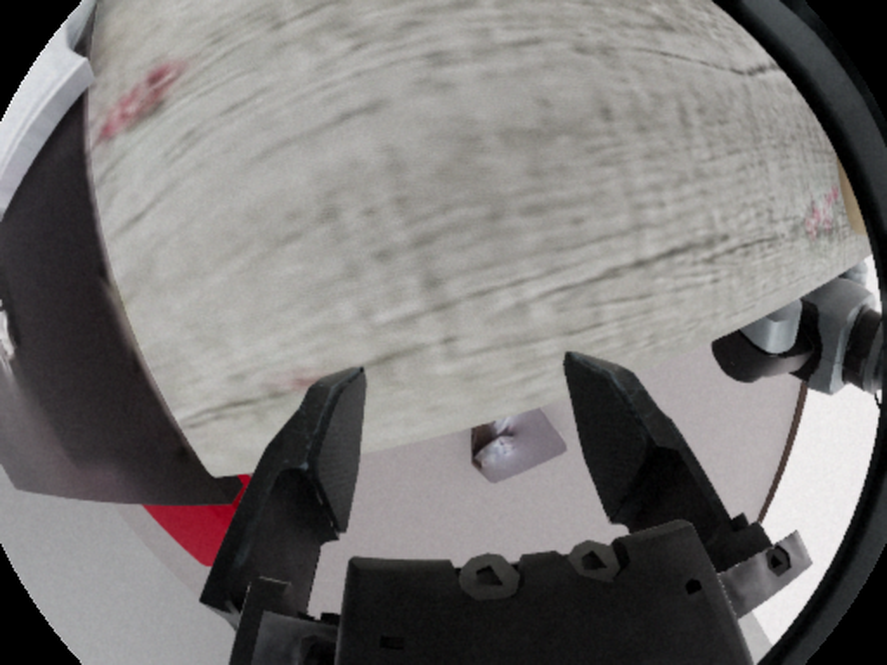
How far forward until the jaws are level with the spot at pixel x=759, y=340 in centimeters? 10.0 centimeters in the pointing direction.
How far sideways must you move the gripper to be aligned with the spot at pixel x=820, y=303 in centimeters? Best guess: 38.9 centimeters to the right.
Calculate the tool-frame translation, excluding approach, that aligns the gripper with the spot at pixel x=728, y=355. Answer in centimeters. Shift 30.2 centimeters to the right and 8.9 centimeters down.
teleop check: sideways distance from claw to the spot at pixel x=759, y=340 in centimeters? 30.0 centimeters to the right.
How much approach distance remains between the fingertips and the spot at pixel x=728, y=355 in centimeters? About 13.3 centimeters along the axis.
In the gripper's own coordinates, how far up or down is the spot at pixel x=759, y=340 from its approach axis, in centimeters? The TCP, moving up or down in the tool frame to center on the spot at pixel x=759, y=340, needs to go 5.2 centimeters down.
